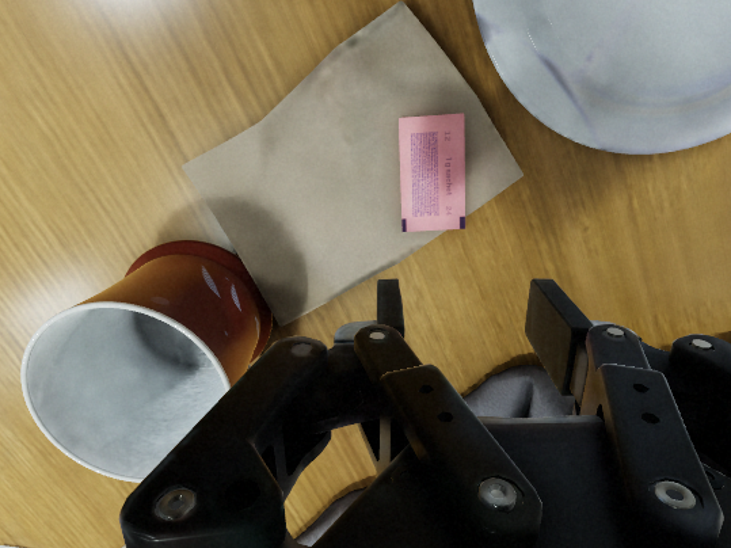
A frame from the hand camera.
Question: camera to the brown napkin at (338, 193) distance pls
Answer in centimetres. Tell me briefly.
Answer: I'd say 27.1 cm.

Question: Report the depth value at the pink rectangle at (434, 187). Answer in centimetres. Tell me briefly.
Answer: The pink rectangle at (434, 187) sits about 26.2 cm away.

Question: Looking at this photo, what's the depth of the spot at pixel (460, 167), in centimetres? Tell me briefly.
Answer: It's 25.9 cm away.

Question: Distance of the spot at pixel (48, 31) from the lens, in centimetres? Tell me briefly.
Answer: The depth is 24.9 cm.

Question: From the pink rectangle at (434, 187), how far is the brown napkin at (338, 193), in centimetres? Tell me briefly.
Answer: Somewhere around 5.2 cm.

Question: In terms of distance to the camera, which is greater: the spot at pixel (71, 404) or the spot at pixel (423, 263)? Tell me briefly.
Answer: Probably the spot at pixel (423, 263).

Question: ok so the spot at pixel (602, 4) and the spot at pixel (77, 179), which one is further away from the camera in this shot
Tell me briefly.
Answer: The more distant is the spot at pixel (77, 179).

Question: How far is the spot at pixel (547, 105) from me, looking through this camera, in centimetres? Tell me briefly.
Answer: 24.8 cm.

